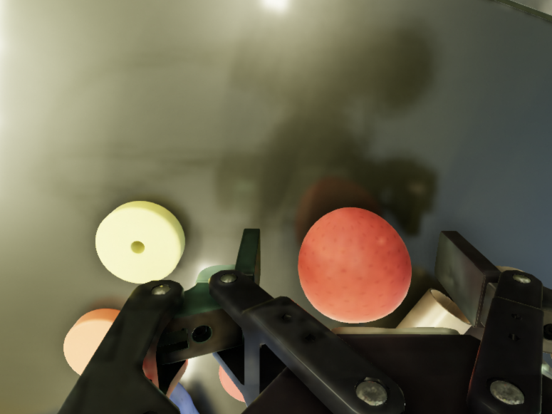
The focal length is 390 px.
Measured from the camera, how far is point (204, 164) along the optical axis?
0.171 m

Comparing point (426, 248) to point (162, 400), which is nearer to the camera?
point (162, 400)

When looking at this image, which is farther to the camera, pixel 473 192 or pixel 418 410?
pixel 473 192

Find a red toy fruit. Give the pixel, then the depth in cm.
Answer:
[369,253], 14.1 cm

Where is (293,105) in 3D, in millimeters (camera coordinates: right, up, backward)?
(8, 43, -162)

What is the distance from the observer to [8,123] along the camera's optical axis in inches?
6.55

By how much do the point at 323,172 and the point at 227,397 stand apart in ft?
0.443

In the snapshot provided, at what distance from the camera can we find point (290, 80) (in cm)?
15.8

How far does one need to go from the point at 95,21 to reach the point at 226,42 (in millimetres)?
51

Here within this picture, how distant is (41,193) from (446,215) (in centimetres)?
18.5

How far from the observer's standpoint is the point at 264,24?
0.496 ft

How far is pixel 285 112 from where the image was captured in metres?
0.163

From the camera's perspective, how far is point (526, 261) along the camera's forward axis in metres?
0.186

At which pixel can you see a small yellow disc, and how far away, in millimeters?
[125,245], 173 millimeters

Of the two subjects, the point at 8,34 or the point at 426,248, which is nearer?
the point at 8,34

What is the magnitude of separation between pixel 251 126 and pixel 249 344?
0.313 ft

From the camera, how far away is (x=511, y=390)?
0.072m

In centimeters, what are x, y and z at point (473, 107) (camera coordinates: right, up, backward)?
(8.6, 4.3, -16.1)

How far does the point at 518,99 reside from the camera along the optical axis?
15.9 cm
